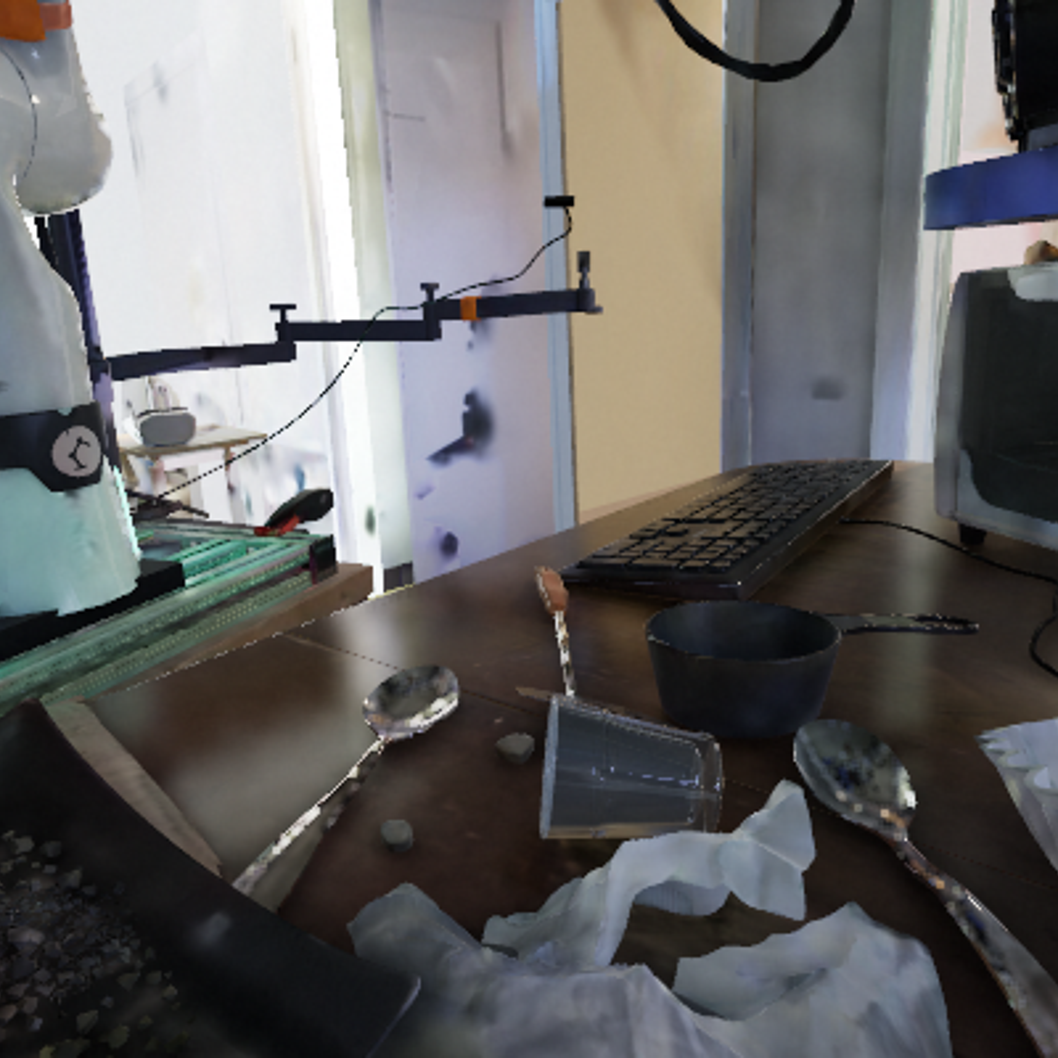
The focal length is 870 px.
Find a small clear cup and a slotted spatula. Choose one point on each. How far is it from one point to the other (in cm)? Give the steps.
Small clear cup: at (596, 749), depth ≈ 31.0 cm
Slotted spatula: at (548, 577), depth ≈ 61.2 cm
Gap across the image ≈ 5.2 cm
Depth gap = 61.2 − 31.0 = 30.2 cm
Total distance = √(gap across the image² + depth gap²) = √(5.2² + 30.2²) = 30.6 cm
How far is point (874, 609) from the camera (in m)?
0.54
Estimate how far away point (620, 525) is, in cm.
79.3
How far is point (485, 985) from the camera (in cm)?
21.9
